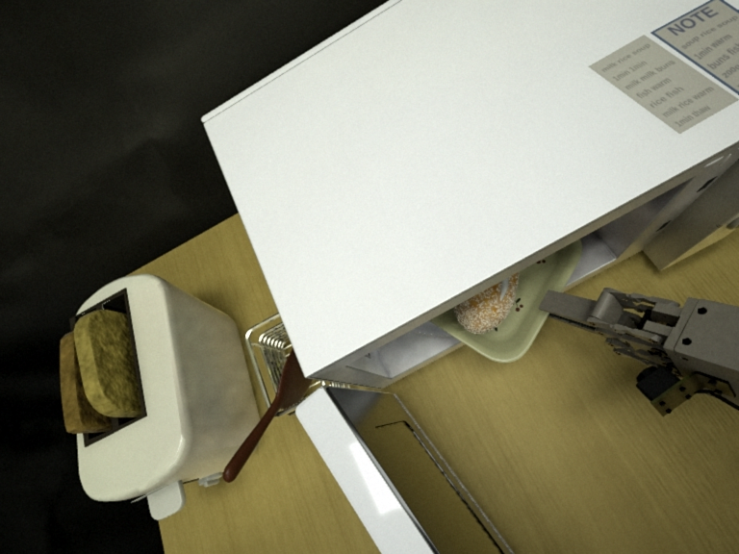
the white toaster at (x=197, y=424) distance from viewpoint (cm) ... 40.7
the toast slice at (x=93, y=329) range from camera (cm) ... 39.7
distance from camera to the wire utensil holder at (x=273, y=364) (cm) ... 50.6
